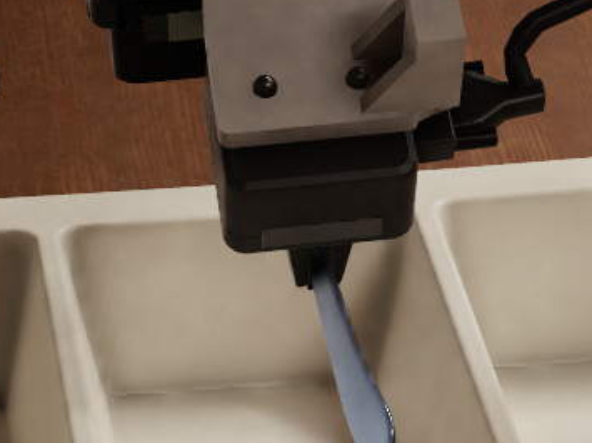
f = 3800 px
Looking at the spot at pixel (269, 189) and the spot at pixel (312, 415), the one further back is the spot at pixel (312, 415).
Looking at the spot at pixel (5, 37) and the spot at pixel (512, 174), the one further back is the spot at pixel (5, 37).
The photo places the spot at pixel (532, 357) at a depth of 1.04 m.
